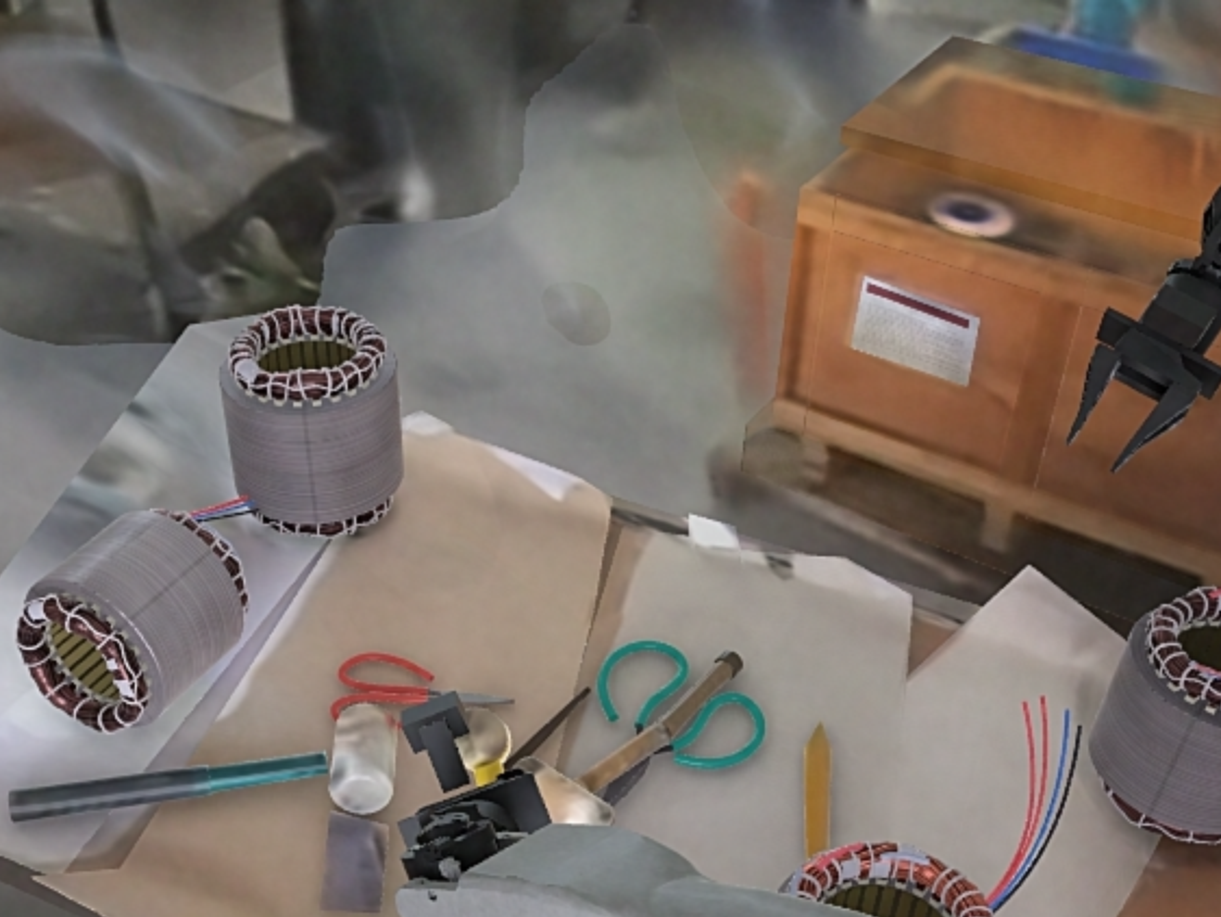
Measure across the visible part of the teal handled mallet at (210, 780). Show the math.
Real size ~ 24.8 cm
Edges: (9, 806), (327, 766)
Apparent size = sqrt((327 - 9)**2 + (806 - 766)**2) = 321 px
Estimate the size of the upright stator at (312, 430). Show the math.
Real size ~ 21.3 cm
Edges: (303, 308), (320, 536)
Apparent size = sqrt((320 - 303)**2 + (536 - 308)**2) = 229 px
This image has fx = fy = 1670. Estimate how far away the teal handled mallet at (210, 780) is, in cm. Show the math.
Depth = focal length * real size / apparent size = 1670 * 24.8 / 321 = 129.0 cm
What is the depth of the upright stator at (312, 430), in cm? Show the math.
Depth = focal length * real size / apparent size = 1670 * 21.3 / 229 = 155.3 cm
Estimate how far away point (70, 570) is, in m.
1.322
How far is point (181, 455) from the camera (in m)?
1.692
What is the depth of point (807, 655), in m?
1.455
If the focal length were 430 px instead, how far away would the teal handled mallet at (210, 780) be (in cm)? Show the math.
Depth = focal length * real size / apparent size = 430 * 24.8 / 321 = 33.2 cm
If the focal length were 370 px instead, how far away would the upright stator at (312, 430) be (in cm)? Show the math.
Depth = focal length * real size / apparent size = 370 * 21.3 / 229 = 34.4 cm
